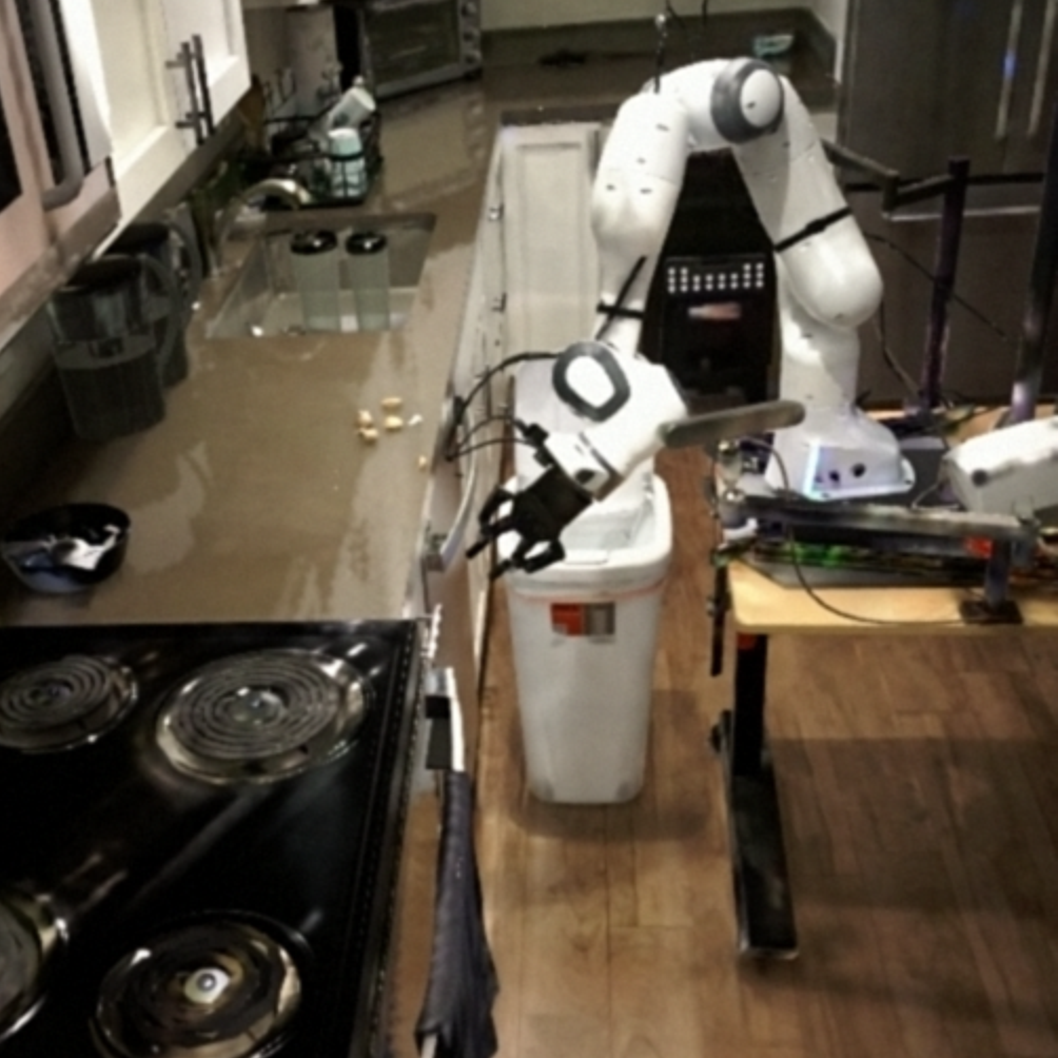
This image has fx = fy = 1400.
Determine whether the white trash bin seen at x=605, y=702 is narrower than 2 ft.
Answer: Yes.
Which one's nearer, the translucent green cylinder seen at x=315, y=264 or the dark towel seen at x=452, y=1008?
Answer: dark towel
